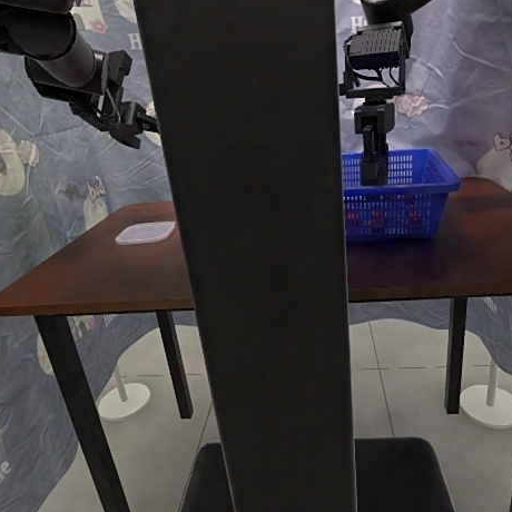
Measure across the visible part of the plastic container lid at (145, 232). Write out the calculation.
Actual size ≈ 12.5 cm
Endpoints: (118, 235), (173, 230)
Size in the image = √((173 − 118)² + (235 − 230)²) = 55 px
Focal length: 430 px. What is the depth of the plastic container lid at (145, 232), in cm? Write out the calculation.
Depth = focal length × actual size ÷ size in the image = 430 × 12.5 ÷ 55 = 97.7 cm
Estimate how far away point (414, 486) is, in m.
0.89
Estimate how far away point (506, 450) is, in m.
1.21
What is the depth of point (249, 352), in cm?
41.8
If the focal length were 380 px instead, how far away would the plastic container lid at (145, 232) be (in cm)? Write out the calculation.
Depth = focal length × actual size ÷ size in the image = 380 × 12.5 ÷ 55 = 86.4 cm
